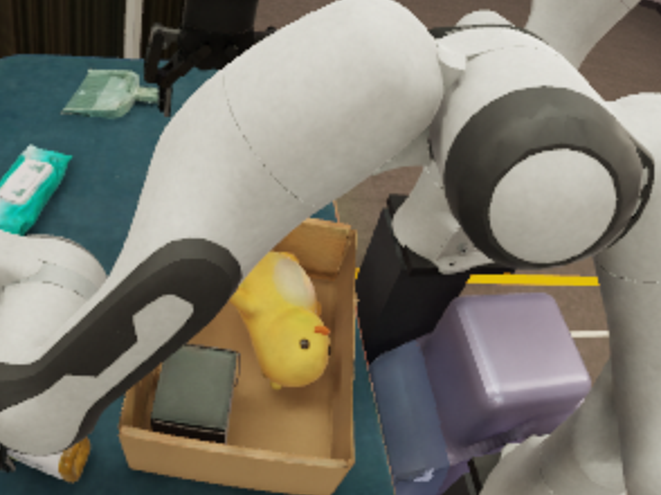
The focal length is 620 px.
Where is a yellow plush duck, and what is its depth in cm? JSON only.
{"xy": [282, 304], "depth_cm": 77.9}
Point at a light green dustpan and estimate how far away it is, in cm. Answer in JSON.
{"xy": [97, 88], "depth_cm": 109.8}
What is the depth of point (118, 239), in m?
0.887
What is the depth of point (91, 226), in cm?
88.8
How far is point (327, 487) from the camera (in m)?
0.685
